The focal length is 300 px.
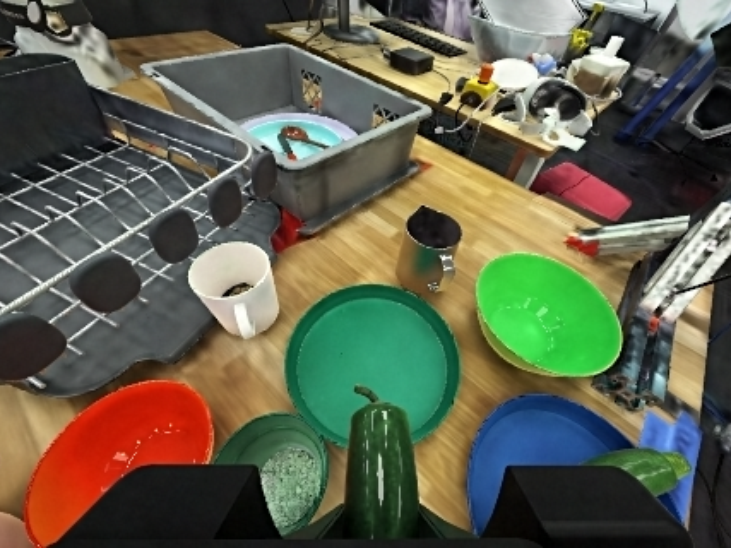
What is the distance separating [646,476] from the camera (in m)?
0.223

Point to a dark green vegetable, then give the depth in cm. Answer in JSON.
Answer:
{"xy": [382, 511], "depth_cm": 11.1}

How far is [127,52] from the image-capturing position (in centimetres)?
87.7

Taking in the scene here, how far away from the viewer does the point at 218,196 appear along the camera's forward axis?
0.300 meters

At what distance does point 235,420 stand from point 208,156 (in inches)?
14.05

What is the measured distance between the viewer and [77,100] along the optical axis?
1.466 feet

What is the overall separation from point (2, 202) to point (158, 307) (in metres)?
0.277

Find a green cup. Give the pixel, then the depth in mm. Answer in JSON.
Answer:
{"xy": [278, 437], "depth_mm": 248}

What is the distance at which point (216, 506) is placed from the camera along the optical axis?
41mm

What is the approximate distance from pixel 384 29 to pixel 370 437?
1596mm

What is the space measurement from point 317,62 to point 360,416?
68.0 cm

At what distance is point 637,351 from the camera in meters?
0.300

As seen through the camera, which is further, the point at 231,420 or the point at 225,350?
the point at 225,350

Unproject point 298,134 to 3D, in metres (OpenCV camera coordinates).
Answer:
(-0.131, -0.285, 0.620)

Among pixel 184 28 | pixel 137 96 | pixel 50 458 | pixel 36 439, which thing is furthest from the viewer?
pixel 184 28

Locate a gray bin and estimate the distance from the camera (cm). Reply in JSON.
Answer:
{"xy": [211, 101], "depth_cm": 60.1}

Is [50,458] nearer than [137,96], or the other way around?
[50,458]

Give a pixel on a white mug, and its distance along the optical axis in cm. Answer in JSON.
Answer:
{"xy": [255, 268], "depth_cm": 34.7}

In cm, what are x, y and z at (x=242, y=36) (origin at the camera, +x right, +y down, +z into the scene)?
(-48.9, -96.3, 125.2)

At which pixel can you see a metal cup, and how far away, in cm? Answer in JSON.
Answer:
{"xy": [439, 250], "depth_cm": 33.1}

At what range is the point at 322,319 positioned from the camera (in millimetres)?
361

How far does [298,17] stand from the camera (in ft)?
4.465

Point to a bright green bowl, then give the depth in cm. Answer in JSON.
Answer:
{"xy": [567, 331], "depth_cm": 34.4}
